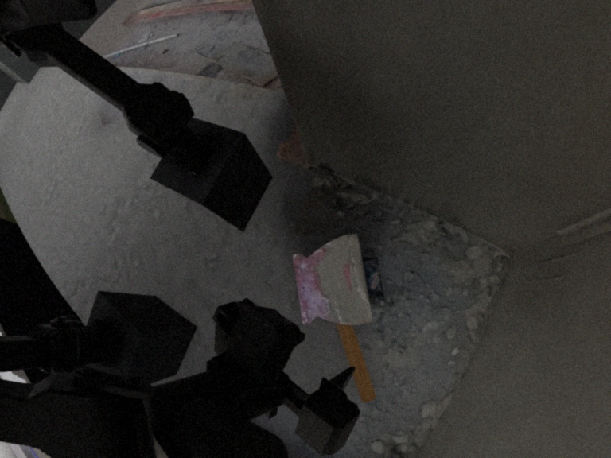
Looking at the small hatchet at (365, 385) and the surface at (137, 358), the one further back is the small hatchet at (365, 385).
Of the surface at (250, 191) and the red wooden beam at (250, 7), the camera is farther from the red wooden beam at (250, 7).
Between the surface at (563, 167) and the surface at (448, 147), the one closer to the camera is the surface at (563, 167).
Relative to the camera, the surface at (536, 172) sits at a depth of 25.6 centimetres.
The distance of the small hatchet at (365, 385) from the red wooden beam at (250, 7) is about 177.7 centimetres.
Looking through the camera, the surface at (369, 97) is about 31.3 centimetres away.
